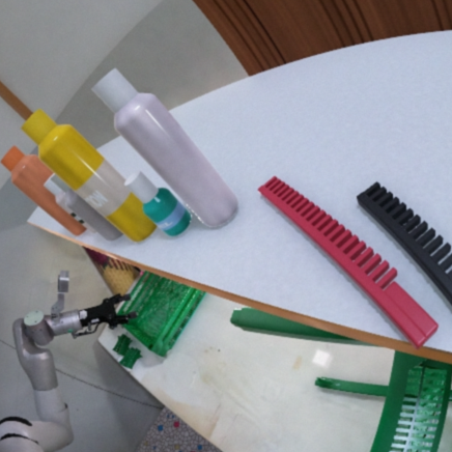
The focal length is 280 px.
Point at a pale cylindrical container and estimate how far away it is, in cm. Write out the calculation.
Position in the image: (208, 194)
Edges: (160, 176), (196, 145)
Apparent size = √((196 − 160)² + (176 − 145)²) = 48 px
Actual size ≈ 2.8 cm
Distance from the camera = focal length × actual size ÷ apparent size = 280 × 2.8 ÷ 48 = 16.3 cm
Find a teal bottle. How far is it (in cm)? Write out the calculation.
Position in the image: (172, 224)
Edges: (153, 198), (185, 230)
Apparent size = √((185 − 153)² + (230 − 198)²) = 45 px
Actual size ≈ 3.3 cm
Distance from the camera = focal length × actual size ÷ apparent size = 280 × 3.3 ÷ 45 = 20.5 cm
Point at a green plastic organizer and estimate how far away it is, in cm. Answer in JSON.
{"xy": [425, 386], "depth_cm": 13.9}
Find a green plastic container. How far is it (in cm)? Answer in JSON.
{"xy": [176, 323], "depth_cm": 82.6}
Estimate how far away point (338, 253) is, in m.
0.108
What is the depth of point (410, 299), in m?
0.076
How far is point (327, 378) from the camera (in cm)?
49.0
